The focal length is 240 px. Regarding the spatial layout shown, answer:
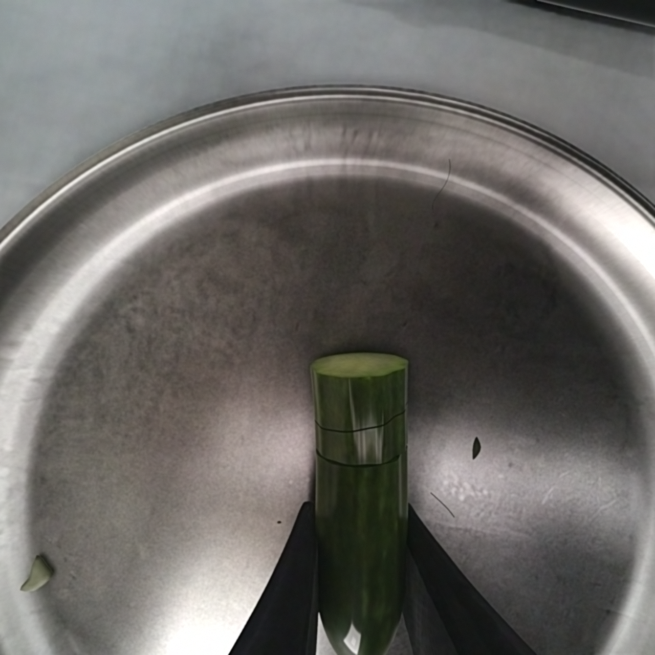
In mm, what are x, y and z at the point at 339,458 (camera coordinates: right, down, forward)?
(3, 32, 58)

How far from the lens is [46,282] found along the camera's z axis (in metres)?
0.07

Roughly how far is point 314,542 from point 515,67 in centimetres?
16.5

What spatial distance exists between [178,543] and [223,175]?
12.3cm

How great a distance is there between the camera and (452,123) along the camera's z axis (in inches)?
2.68

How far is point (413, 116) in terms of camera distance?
0.223ft

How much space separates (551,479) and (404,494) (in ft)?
0.21

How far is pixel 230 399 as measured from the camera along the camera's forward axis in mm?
82

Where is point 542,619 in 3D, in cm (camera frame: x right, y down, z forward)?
(7.7, 10.5, 8.6)

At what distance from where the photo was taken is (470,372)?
0.275 ft

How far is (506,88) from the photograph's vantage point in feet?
0.28

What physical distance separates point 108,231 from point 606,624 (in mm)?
217

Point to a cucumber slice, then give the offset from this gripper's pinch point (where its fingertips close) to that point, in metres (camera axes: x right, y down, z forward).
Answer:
(343, 389), offset (-0.006, -0.053, -0.024)

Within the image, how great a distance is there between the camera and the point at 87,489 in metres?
0.08

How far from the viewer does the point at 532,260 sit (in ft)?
0.27
